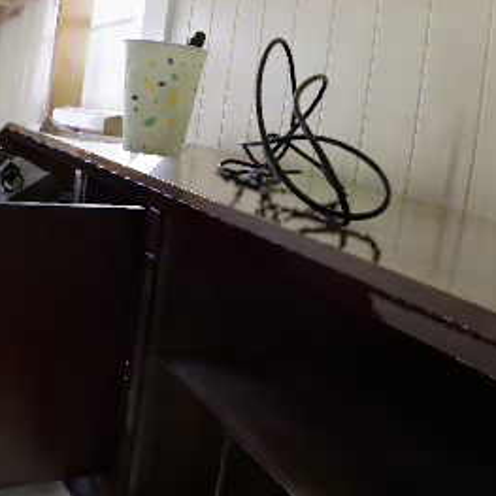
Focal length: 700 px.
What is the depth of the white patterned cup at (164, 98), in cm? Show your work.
Real span: about 6.9 cm
Edge pixels: (124, 93), (194, 103)
Span in the image = sqrt((194 - 124)^2 + (103 - 93)^2) = 71 px
Depth = focal length * real span / span in the image = 700 * 6.9 / 71 = 68.0 cm
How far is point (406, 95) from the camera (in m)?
0.660
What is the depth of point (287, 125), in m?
0.864
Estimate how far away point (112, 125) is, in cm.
89.1
